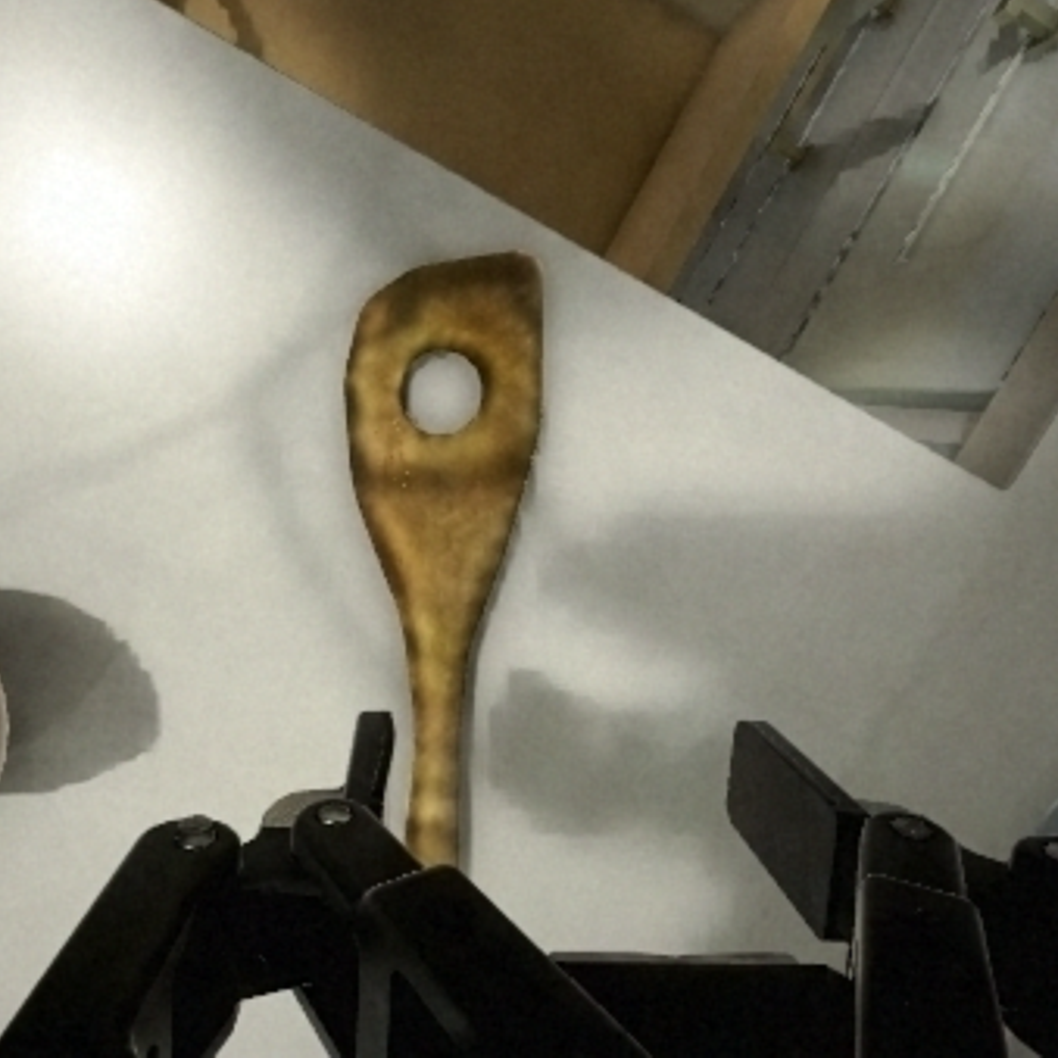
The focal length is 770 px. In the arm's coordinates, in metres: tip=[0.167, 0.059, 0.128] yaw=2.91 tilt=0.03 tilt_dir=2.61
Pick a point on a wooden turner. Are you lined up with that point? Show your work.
Wooden turner: pixel (450, 538)
Where the gripper would land: (500, 618)
Offset right in the image: about -0.018 m
Offset up in the image: about 0.028 m
Image right, in the arm's axes = (cos(yaw), sin(yaw)) = (cos(2.91), sin(2.91)) = (-0.973, 0.230)
Image up, in the arm's axes = (-sin(yaw), cos(yaw)) = (-0.230, -0.973)
Move = offset right * image right + offset up * image up = -0.018 * (-0.973, 0.230) + 0.028 * (-0.230, -0.973) = (0.011, -0.031) m
Goal = tip + move = (0.167, 0.059) + (0.011, -0.031) = (0.178, 0.028) m
Length of the move = sqrt(0.011^2 + (-0.031)^2) = 0.033 m
Lined up (within 0.02 m)? 0.033 >= 0.02, so no
